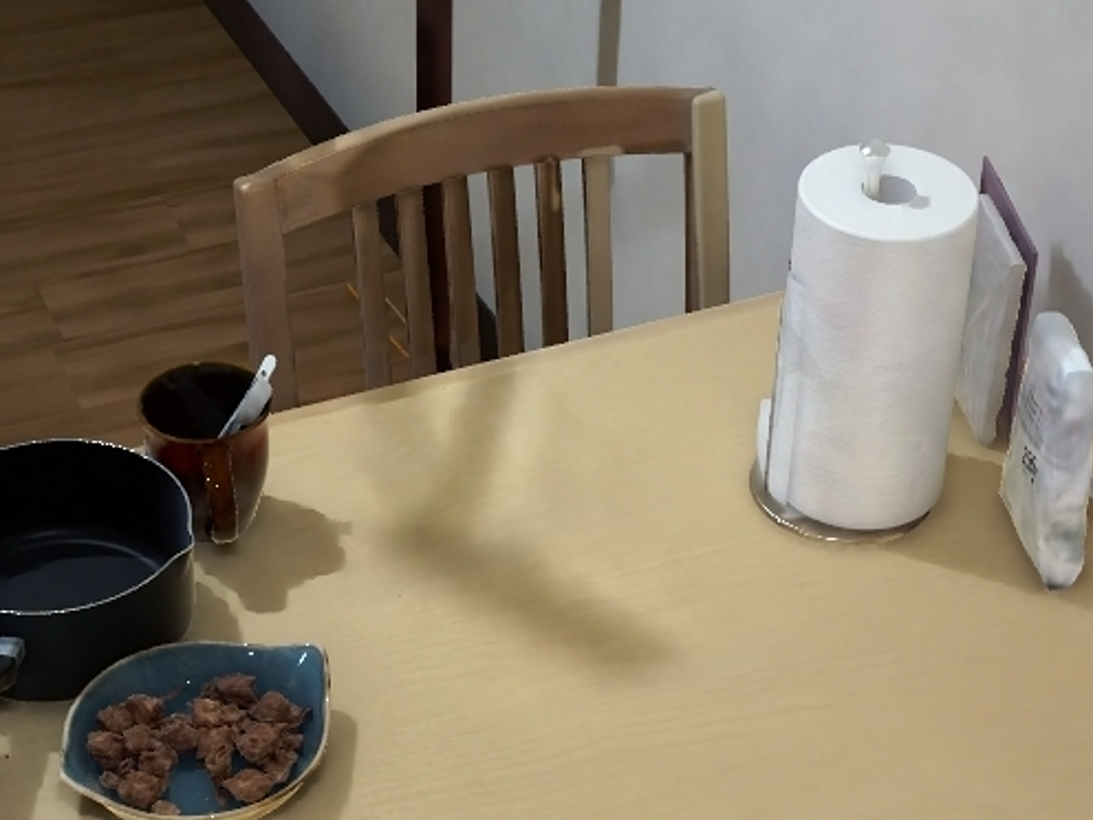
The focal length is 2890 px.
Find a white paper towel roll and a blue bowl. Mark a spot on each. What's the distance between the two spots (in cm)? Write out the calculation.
White paper towel roll: at (875, 265), depth ≈ 215.5 cm
Blue bowl: at (168, 671), depth ≈ 209.6 cm
Gap in the image plane ≈ 59.5 cm
Depth gap = 215.5 - 209.6 = 5.9 cm
Distance = √(gap in the image plane² + depth gap²) = √(59.5² + 5.9²) = 59.8 cm
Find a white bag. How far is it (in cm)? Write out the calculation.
Location: (1072, 402)
Opposite edges: (1034, 321), (1067, 586)
Size in the image = √((1067 - 1034)² + (586 - 321)²) = 267 px
Real size ≈ 21.1 cm
Depth = focal length · real size / size in the image = 2890 · 21.1 / 267 = 228.4 cm
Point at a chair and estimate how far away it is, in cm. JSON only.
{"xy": [499, 120], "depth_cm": 262.5}
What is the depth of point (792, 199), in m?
2.88
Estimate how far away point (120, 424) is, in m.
3.64
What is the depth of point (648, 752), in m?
2.08
